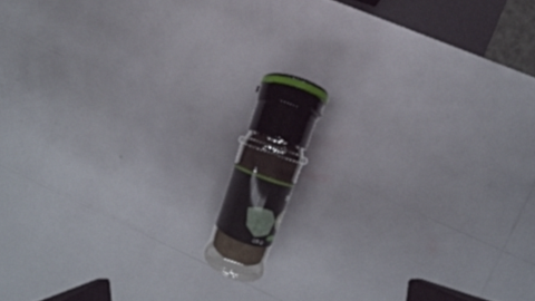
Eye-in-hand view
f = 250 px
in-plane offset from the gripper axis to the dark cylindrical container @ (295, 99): 23 millimeters to the right / 56 millimeters up
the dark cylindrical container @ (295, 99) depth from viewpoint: 130 millimeters
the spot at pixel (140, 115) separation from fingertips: 151 millimeters
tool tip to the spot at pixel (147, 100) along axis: 123 millimeters
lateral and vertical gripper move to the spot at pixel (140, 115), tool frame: 76 millimeters to the left / 47 millimeters up
